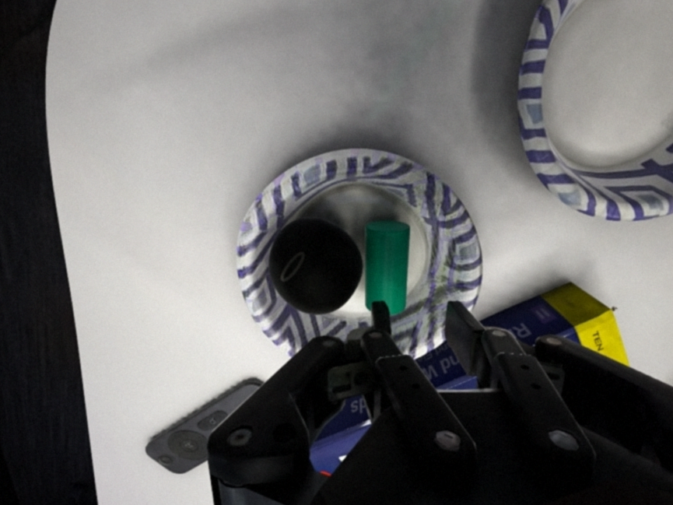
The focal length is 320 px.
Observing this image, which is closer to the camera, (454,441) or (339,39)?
(454,441)

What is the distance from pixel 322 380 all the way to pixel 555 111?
8.03 inches

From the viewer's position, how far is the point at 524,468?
0.065m

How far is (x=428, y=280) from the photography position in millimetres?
226

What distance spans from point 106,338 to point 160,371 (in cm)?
4.9

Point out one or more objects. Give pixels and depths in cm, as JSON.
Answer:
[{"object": "green cylinder block", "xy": [382, 240], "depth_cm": 19.2}]

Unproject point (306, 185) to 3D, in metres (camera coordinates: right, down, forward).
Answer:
(-0.015, -0.036, 0.179)

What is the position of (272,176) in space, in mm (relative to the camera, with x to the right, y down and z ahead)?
(-40, -49, 215)

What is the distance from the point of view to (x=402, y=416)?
7.6 centimetres

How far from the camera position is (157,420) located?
0.298 metres

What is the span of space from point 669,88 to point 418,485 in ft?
0.850

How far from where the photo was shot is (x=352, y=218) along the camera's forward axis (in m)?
0.220

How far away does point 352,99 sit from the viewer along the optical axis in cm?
19.6

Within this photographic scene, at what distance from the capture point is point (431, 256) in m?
0.222

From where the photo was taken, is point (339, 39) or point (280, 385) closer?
point (280, 385)

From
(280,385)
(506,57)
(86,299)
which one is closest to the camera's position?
(280,385)

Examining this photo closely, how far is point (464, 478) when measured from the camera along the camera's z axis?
0.060 metres

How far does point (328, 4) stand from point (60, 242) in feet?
4.220
